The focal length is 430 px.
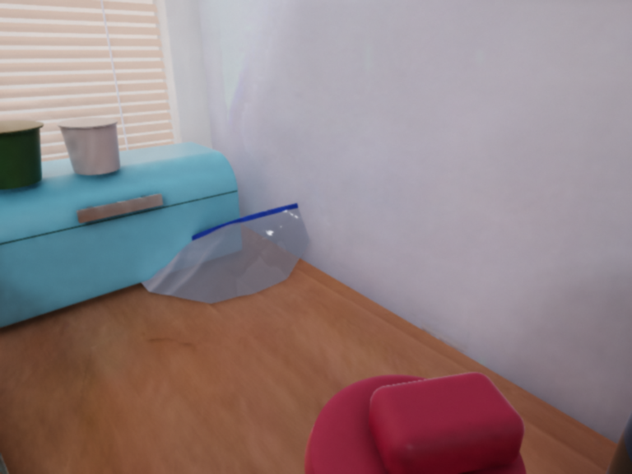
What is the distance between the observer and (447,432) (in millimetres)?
95

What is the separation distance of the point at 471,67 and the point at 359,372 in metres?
0.35

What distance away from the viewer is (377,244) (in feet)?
1.95

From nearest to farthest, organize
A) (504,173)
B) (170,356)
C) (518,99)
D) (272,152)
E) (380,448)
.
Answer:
(380,448) → (518,99) → (504,173) → (170,356) → (272,152)

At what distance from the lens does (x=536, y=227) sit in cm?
41.2

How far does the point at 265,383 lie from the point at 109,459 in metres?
0.16

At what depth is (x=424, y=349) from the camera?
1.738ft

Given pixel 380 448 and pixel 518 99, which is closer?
pixel 380 448

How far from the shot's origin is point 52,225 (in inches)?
21.95

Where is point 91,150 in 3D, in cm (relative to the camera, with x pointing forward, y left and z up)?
(58.2, 30.7, 11.9)

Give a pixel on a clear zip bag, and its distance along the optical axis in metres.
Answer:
(209,274), 0.646 metres

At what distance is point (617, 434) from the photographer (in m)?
0.40

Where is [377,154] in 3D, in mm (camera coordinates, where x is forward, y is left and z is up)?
(550, -79, 107)

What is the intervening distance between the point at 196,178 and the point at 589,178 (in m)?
0.53

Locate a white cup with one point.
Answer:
[95, 137]

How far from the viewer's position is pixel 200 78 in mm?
857

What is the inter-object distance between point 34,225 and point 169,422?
1.042ft

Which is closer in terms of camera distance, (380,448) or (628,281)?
(380,448)

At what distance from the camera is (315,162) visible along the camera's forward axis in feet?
2.15
